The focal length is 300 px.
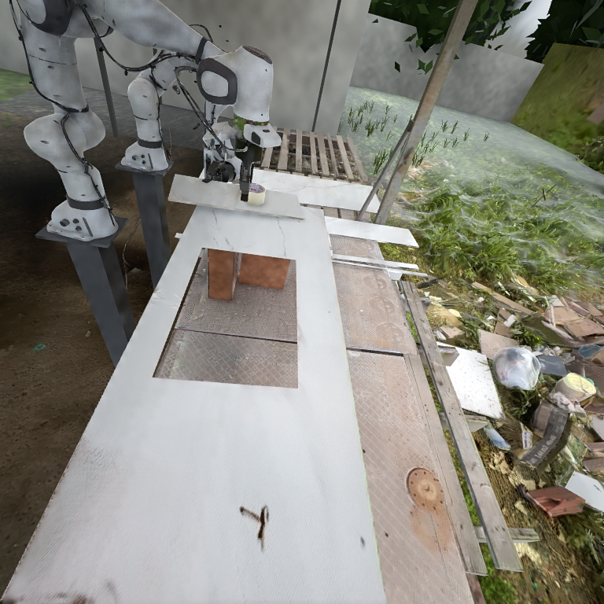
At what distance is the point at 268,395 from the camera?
2.019 ft

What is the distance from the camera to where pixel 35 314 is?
2004 mm

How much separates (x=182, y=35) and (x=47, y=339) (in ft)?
6.439

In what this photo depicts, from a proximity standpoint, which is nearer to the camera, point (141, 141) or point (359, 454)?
point (359, 454)

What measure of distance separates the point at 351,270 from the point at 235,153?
840mm

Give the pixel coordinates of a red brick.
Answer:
[218, 278]

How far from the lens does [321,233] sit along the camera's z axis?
112.2 centimetres

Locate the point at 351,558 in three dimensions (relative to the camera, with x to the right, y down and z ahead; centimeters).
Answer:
(7.5, 38.6, 45.2)

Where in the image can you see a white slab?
[156, 458]

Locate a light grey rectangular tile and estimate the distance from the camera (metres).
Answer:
(185, 193), 1.078 metres

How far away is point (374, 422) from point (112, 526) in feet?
2.343

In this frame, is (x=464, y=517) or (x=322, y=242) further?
(x=322, y=242)

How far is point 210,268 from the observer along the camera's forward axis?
1.075 metres

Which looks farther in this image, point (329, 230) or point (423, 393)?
point (329, 230)

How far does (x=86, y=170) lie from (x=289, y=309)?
2.692 feet

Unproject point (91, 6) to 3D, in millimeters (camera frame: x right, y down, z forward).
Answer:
(-468, -657, 669)

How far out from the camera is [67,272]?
2.308 metres

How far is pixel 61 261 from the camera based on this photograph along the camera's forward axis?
2382 millimetres

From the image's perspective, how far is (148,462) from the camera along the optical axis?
0.491 m

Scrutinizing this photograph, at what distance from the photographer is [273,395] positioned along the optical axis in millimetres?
617
